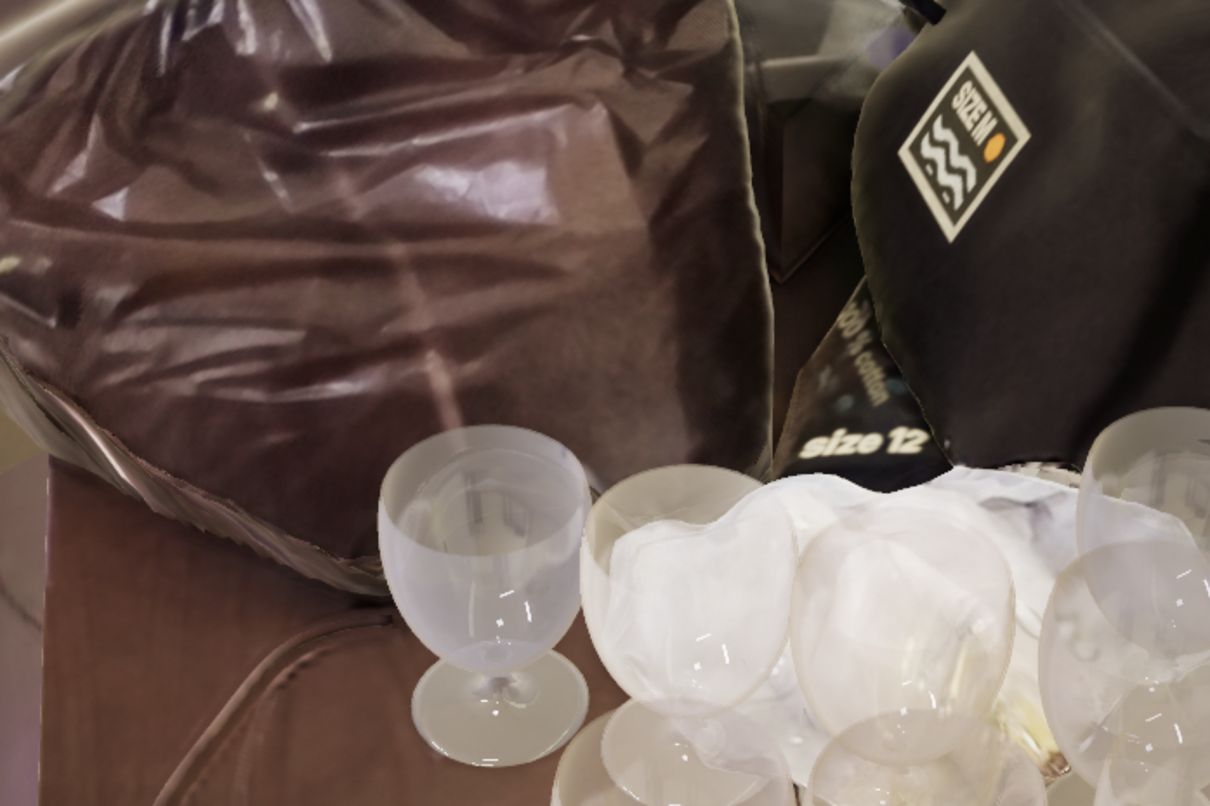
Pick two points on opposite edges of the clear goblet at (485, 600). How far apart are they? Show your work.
Real span ≈ 12.6 cm
Endpoints: (485, 423), (485, 766)
Span in the image = 766 − 423 = 343 px
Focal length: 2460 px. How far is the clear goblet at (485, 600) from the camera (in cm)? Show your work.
Depth = focal length × real span / span in the image = 2460 × 12.6 / 343 = 90.4 cm
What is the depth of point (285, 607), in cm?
96.9
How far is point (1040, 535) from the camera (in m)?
0.924
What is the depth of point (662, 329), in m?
0.938
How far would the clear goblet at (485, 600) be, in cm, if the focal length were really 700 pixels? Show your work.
Depth = focal length × real span / span in the image = 700 × 12.6 / 343 = 25.7 cm
